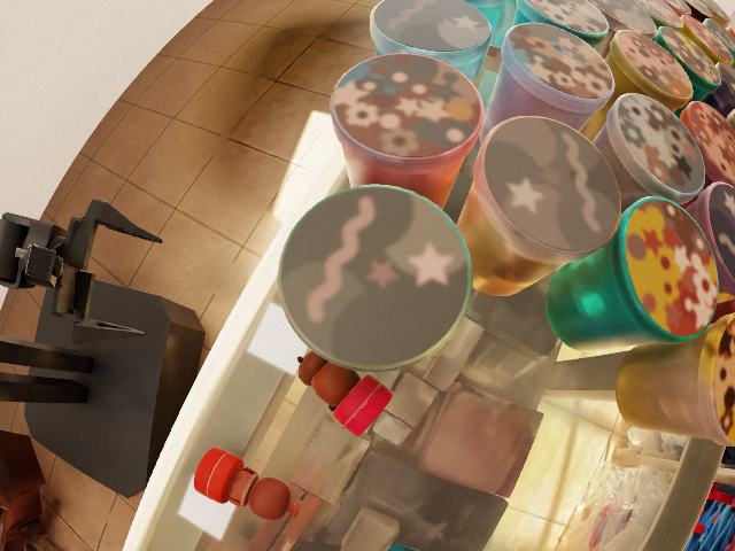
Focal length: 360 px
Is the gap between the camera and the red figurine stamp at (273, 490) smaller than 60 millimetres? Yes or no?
no
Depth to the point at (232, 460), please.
122 millimetres, roughly.
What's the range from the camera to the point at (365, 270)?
The point at (365, 270) sits about 88 millimetres away.
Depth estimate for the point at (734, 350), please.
I'd say 76 millimetres.
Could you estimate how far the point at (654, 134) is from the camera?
Depth: 100 millimetres.
